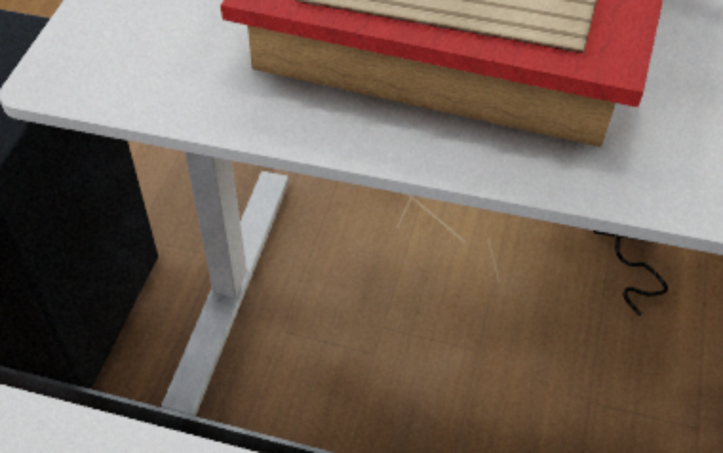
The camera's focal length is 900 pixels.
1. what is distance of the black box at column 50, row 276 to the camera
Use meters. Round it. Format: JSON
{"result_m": 1.4}
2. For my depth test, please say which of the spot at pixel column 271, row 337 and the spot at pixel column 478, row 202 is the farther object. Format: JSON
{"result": "spot at pixel column 271, row 337"}
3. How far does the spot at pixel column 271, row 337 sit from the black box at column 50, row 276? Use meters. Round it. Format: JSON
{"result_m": 0.5}
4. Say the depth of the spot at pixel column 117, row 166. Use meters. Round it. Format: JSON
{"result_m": 1.5}
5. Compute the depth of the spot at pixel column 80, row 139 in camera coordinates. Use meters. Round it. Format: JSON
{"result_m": 1.4}
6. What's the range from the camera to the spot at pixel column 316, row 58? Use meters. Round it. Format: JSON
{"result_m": 1.0}
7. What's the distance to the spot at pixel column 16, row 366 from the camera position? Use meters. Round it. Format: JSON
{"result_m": 1.6}
